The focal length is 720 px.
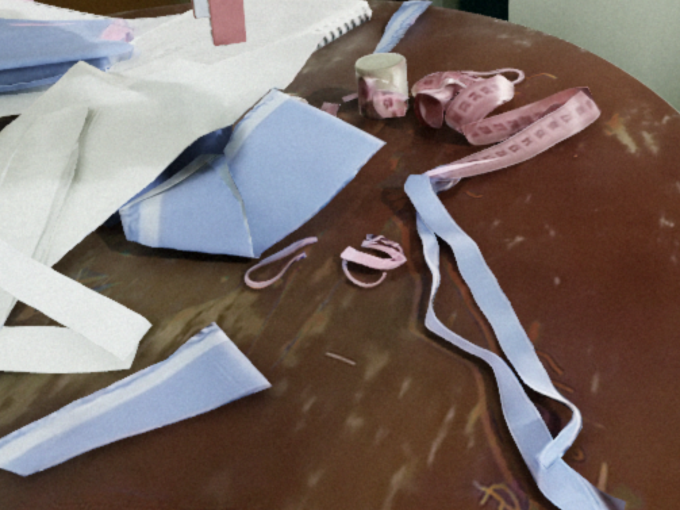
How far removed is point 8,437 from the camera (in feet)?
0.965

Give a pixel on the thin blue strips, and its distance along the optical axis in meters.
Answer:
(430, 211), 0.393 meters

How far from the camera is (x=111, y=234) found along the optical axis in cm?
42.8

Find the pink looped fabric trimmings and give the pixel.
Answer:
(349, 252)

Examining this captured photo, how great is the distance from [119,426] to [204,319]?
73 mm

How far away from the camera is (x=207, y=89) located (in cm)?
46.7

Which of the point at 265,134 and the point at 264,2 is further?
the point at 264,2

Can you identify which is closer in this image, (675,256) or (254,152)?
(675,256)

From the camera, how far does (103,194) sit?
1.364ft

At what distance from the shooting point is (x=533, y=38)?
24.89 inches

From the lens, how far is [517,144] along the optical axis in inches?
17.79

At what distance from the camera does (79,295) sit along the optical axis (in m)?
0.337

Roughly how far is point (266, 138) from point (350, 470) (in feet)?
0.719

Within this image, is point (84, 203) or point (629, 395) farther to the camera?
point (84, 203)

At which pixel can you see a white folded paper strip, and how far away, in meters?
(118, 328), 0.330 meters

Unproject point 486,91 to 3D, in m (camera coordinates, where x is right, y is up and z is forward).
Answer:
(0.098, 0.110, 0.482)

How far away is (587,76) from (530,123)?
103 mm

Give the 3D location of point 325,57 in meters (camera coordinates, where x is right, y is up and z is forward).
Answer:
(-0.014, 0.180, 0.653)

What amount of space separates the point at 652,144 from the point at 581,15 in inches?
65.00

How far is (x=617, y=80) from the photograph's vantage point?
21.09 inches
